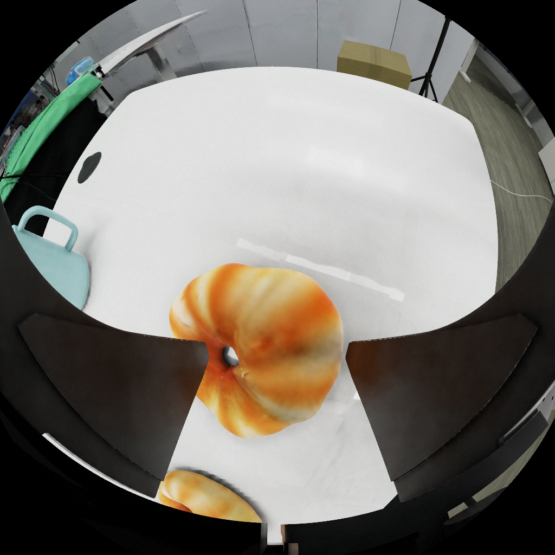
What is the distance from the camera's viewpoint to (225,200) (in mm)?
157

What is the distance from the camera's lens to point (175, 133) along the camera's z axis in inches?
7.28

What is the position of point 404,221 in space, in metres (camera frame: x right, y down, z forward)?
(0.094, -0.041, 0.137)

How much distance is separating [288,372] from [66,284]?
0.21 m

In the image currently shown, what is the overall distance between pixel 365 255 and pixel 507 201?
1679mm

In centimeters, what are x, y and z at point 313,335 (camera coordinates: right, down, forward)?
(1.5, 2.4, 8.7)

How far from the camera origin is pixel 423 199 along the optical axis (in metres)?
0.14

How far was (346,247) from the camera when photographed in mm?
139

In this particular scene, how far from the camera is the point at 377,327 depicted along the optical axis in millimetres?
127

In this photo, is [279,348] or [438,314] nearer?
[279,348]

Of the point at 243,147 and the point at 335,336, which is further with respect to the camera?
the point at 243,147

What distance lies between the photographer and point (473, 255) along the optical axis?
125 millimetres

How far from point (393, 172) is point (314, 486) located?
26.0 cm

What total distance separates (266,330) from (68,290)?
19.6 cm

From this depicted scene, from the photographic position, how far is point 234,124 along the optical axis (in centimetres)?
17.4

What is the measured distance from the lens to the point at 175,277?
0.15 metres
